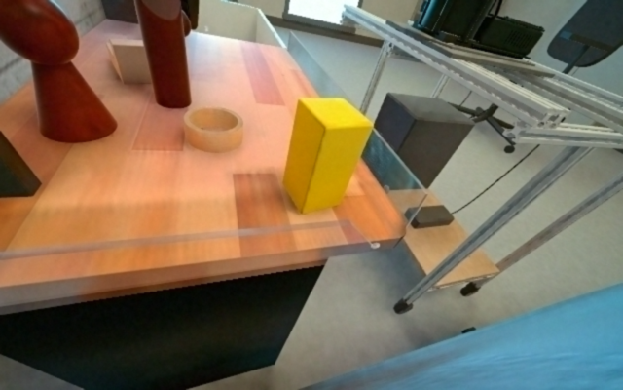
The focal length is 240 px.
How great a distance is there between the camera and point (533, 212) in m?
1.254

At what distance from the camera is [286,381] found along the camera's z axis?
0.526m

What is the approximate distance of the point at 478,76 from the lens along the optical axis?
29.7 cm

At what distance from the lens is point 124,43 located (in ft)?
0.647

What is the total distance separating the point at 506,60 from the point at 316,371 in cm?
69.9

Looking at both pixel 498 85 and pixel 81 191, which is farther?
pixel 498 85

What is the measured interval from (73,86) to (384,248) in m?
0.206

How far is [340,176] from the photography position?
139 millimetres

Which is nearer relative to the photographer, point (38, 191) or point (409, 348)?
point (38, 191)

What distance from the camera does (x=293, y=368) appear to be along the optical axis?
21.51 inches

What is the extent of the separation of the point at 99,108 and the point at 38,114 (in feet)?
0.094

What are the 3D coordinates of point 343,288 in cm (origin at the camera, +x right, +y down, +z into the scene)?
(9.2, 27.1, 71.3)

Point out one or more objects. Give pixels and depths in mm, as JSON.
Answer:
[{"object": "light wooden ring", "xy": [232, 139], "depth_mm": 172}, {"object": "brown block", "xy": [175, 92], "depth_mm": 193}, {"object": "yellow block", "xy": [329, 153], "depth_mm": 121}]

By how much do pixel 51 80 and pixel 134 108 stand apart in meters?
0.059

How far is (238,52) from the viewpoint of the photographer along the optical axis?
34.5cm

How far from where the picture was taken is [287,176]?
0.154 meters

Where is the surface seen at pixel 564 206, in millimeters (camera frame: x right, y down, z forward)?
(1416, 63, 1371)

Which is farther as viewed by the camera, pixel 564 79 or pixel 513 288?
pixel 513 288
